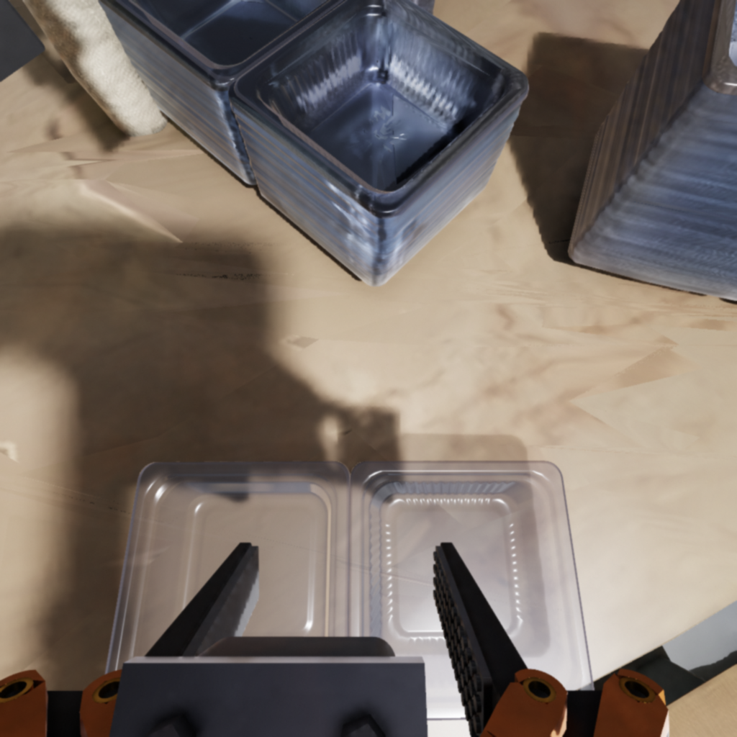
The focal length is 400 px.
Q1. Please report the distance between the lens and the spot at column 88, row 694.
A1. Roughly 77 millimeters from the viewpoint.

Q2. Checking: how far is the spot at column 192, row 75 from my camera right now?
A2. Roughly 197 millimeters.

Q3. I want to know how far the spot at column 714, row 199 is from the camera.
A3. It's roughly 183 millimeters from the lens.

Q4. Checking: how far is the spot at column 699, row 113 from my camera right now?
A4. 155 millimeters, roughly.

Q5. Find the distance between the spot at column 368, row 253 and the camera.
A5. Roughly 204 millimeters.

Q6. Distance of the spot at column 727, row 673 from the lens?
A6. About 322 millimeters.

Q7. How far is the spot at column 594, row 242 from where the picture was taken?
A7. I'd estimate 225 millimeters.

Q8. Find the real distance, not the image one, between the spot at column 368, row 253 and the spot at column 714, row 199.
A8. Just about 160 millimeters.

